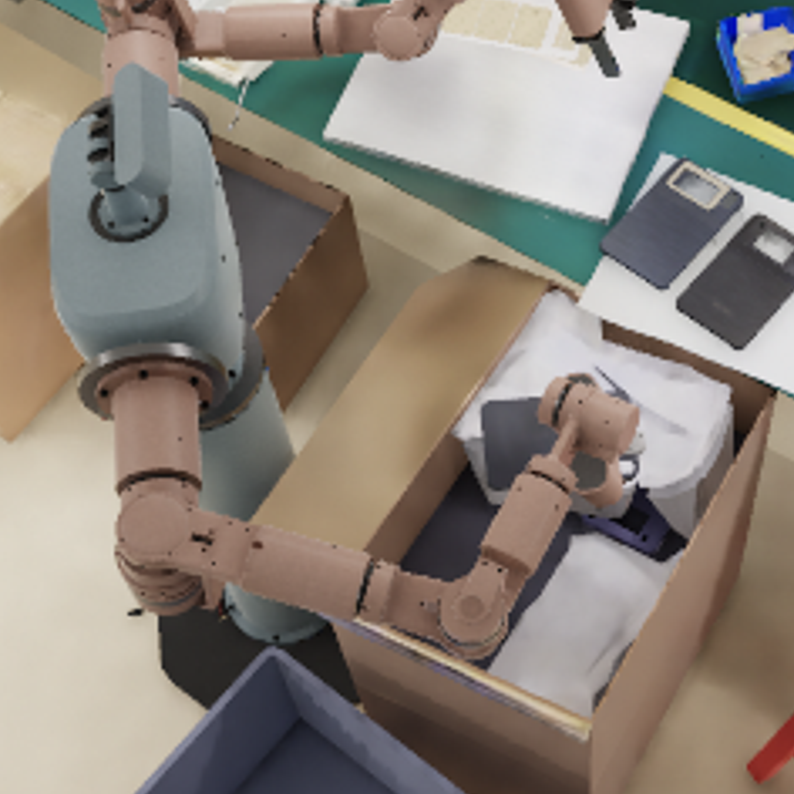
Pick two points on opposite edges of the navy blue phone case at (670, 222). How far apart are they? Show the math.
Physical span ≈ 12.3 cm
Opposite edges: (643, 197), (702, 252)
Apparent span = sqrt((702 - 643)^2 + (252 - 197)^2) = 81 px
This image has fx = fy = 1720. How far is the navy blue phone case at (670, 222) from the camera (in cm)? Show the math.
Distance from the camera = focal length * physical span / apparent span = 1720 * 12.3 / 81 = 261.2 cm
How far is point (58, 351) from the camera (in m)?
3.143
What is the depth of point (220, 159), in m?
3.159
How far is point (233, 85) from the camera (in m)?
2.631
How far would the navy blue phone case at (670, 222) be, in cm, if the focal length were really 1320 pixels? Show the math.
Distance from the camera = focal length * physical span / apparent span = 1320 * 12.3 / 81 = 200.4 cm
